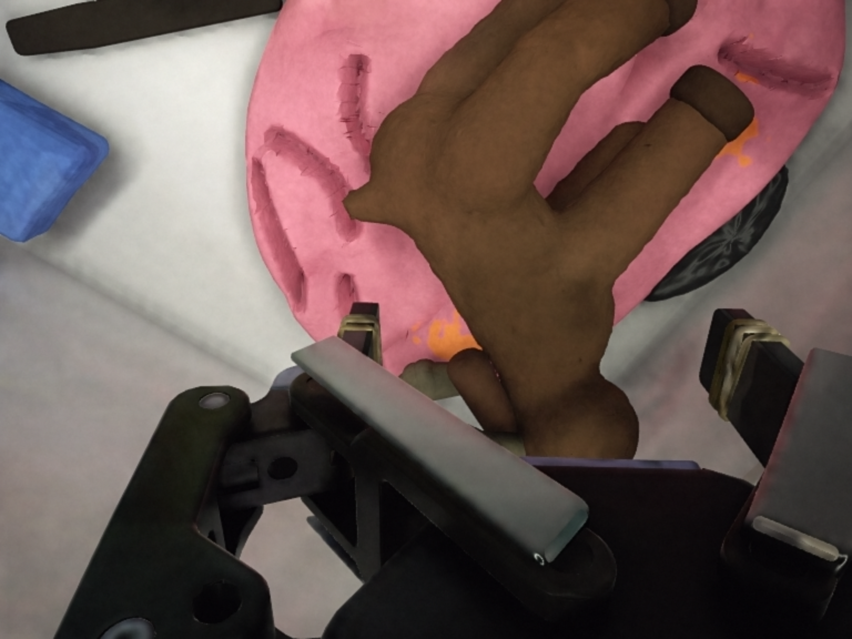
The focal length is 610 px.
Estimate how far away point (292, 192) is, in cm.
22.4
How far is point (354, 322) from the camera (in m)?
0.14
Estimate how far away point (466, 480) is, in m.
0.08
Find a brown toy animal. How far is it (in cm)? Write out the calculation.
Pixel: (549, 260)
Opposite edges: (371, 145), (648, 242)
Size in pixels = √((648 - 371)² + (242 - 145)²) = 293 px
Real size ≈ 9.3 cm
Depth = focal length · real size / size in pixels = 610 · 9.3 / 293 = 19.4 cm
